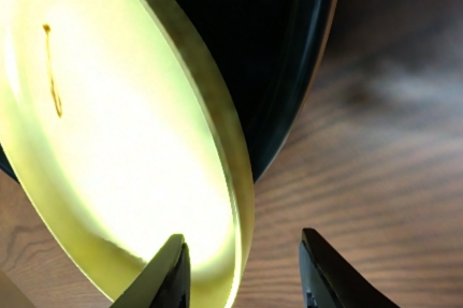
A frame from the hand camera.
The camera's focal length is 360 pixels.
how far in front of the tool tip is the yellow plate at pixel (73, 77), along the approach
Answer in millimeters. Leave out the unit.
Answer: 87
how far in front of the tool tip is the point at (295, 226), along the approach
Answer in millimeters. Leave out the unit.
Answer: 54
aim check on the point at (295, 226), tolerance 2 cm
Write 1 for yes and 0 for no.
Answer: 0
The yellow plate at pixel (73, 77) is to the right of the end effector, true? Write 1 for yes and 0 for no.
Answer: 0
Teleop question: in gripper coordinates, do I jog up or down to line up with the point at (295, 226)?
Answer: down
